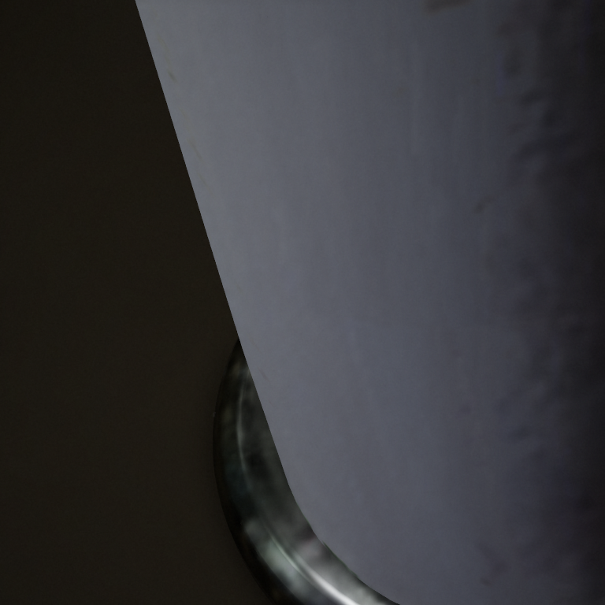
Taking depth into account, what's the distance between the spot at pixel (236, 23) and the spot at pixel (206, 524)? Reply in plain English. I'd say 27.2 centimeters.
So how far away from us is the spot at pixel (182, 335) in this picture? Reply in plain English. Approximately 70.8 centimeters.
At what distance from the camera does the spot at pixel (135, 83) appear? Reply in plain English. I'd say 76.6 centimeters.
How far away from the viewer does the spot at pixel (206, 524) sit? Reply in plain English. Close to 67.1 centimeters.
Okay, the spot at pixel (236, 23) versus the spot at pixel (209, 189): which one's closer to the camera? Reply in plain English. Looks like the spot at pixel (236, 23).
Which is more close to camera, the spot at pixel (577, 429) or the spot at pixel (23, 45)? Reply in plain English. The spot at pixel (577, 429) is nearer.
